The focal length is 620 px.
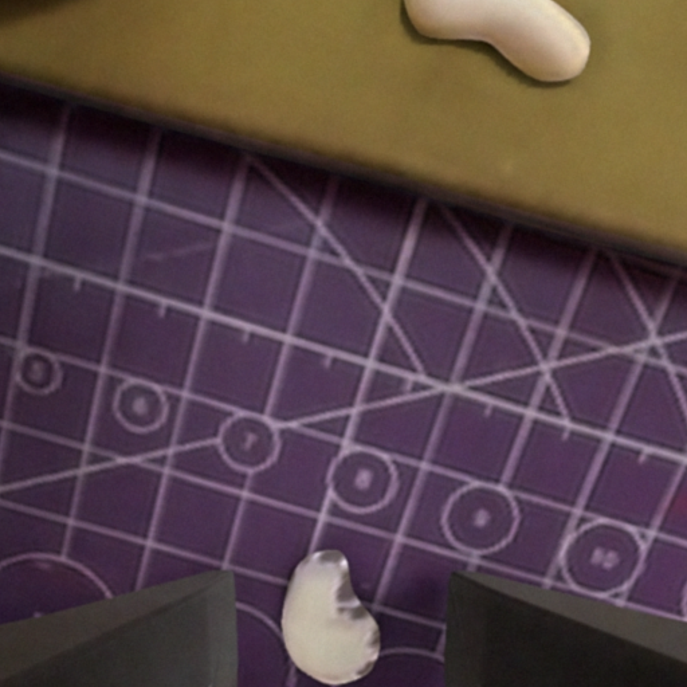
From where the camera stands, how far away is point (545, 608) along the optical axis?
0.041 metres

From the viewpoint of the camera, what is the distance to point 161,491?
75 millimetres

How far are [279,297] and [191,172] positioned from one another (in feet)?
0.055

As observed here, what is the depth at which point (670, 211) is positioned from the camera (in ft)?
0.214

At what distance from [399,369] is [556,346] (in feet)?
0.061

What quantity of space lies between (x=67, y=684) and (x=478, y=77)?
0.061 metres

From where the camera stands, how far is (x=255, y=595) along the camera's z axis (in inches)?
3.01

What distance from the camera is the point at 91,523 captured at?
7.5 centimetres

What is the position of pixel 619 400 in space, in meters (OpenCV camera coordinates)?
(0.033, 0.008, 0.076)

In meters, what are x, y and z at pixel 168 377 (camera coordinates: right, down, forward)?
(-0.021, 0.005, 0.074)

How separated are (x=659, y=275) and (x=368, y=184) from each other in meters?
0.035

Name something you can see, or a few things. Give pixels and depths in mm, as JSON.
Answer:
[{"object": "small pale clay scrap", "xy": [318, 593], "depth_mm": 72}]

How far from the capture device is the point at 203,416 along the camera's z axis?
0.075 metres

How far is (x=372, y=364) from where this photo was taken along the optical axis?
7.5 centimetres

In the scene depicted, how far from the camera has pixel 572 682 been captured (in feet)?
0.117
